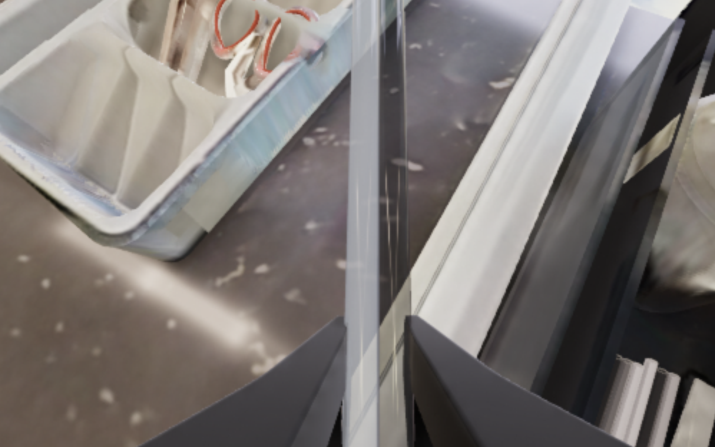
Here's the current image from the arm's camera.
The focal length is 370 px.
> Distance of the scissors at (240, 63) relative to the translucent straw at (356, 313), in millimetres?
Approx. 266 mm.
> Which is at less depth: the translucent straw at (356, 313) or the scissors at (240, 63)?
The translucent straw.
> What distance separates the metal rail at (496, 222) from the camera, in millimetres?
Approx. 236 mm.
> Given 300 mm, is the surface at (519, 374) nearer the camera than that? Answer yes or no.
Yes.
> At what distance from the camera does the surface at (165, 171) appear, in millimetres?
Approx. 262 mm.
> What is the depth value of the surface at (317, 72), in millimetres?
Approx. 278 mm.
